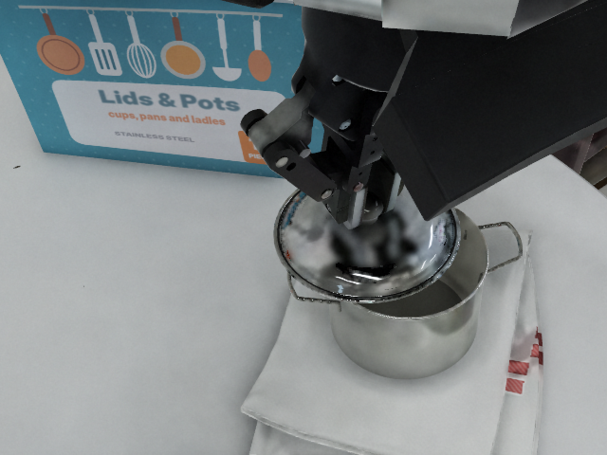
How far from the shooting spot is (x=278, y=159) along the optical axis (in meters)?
0.358

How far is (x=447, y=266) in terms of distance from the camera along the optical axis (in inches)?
17.48

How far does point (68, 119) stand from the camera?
0.658 meters

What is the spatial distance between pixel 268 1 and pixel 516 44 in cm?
10.1

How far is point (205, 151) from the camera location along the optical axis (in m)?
0.647

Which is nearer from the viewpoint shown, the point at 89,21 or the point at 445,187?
the point at 445,187

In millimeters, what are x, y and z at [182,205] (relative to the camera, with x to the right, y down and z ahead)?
(-87, -16, 641)

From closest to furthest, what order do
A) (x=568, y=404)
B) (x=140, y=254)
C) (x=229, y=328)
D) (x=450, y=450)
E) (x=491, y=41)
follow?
(x=491, y=41) → (x=450, y=450) → (x=568, y=404) → (x=229, y=328) → (x=140, y=254)

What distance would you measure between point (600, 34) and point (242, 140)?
37.7cm

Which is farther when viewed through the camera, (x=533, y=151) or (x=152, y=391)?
(x=152, y=391)

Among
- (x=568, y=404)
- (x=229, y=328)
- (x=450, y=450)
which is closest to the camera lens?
(x=450, y=450)

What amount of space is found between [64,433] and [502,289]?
0.911 feet

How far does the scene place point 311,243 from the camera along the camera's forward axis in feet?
1.472

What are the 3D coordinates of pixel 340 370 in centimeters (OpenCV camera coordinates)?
(2.1, 8.3, 51.8)

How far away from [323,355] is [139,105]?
23.1cm

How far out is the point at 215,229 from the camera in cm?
62.2

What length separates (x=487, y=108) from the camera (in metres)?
0.263

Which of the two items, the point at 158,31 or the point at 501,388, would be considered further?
the point at 158,31

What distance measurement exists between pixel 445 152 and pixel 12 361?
389mm

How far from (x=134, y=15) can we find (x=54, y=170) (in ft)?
0.523

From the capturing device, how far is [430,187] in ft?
0.845

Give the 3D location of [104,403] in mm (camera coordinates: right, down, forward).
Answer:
(-119, 106, 531)

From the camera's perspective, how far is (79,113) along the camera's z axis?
2.133 feet
